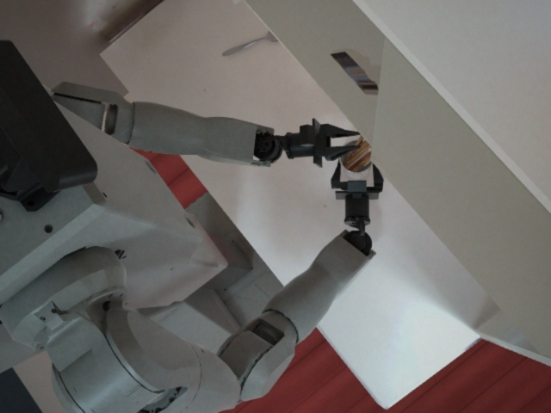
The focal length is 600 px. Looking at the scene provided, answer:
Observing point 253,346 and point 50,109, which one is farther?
point 253,346

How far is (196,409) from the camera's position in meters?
0.868

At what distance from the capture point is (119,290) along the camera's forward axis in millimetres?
733

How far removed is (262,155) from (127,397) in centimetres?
78.3

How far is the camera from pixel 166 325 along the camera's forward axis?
71.00 inches

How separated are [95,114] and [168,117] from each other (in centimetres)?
14.6

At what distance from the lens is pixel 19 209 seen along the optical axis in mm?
641

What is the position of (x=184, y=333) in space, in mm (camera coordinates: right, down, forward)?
(-276, 386, 1825)

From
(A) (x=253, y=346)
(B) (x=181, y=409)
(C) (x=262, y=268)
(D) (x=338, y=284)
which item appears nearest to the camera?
(B) (x=181, y=409)

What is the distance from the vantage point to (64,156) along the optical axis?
0.543m

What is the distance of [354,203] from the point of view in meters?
1.402

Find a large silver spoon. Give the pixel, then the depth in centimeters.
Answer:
[270,37], 157.8 centimeters

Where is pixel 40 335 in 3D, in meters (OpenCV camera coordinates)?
(-0.270, 0.148, 0.687)

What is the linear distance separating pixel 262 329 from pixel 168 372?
0.451 meters

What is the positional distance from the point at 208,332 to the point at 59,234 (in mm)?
1260

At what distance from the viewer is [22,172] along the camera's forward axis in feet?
1.899

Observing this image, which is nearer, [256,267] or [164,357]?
[164,357]

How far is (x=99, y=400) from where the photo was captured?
67.3 centimetres
